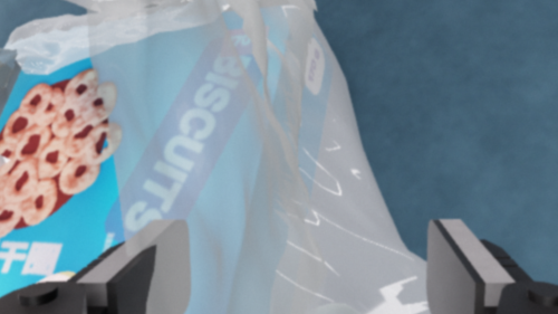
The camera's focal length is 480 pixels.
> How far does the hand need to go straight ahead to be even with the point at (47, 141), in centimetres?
10.7 cm
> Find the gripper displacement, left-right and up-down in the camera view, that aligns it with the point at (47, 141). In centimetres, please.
Left 12.3 cm, then up 1.3 cm
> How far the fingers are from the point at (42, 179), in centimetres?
15.3 cm
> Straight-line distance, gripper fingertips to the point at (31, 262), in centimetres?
14.0 cm
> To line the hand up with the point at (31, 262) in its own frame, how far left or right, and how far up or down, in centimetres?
Left 11.4 cm, then down 3.1 cm
